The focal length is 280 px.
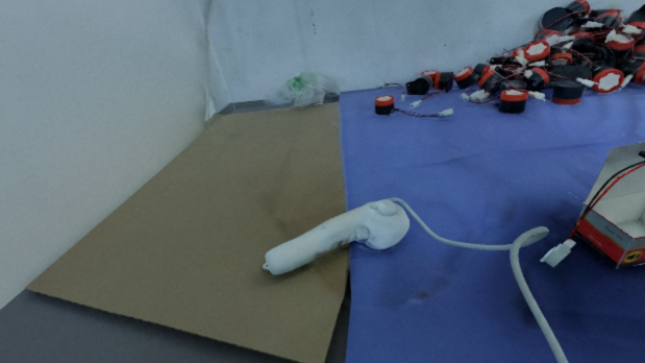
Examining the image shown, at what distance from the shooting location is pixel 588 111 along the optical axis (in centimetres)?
58.6

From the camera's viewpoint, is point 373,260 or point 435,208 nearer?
point 373,260

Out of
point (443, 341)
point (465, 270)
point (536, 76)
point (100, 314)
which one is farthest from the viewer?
point (536, 76)

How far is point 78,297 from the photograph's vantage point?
37.8 cm

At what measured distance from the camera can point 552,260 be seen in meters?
0.26

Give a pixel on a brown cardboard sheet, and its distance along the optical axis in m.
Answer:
(171, 262), 0.402 m

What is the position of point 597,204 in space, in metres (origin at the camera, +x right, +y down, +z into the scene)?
(0.314, 0.026, 0.317)

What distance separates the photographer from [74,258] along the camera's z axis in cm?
45.3

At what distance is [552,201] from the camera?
0.39 m

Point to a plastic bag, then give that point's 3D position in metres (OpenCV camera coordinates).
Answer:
[305,95], at (-0.051, -0.274, 0.871)

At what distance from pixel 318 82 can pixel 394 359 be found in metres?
0.79

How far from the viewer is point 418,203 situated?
0.43m

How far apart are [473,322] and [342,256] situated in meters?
0.15

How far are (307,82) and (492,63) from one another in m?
0.56

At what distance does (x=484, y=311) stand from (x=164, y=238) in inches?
17.98

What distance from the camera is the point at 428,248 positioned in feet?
1.16

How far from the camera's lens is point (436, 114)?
0.70m

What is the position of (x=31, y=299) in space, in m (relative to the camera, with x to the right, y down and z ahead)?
(-0.430, 0.175, 0.412)

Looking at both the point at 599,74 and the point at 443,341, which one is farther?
the point at 599,74
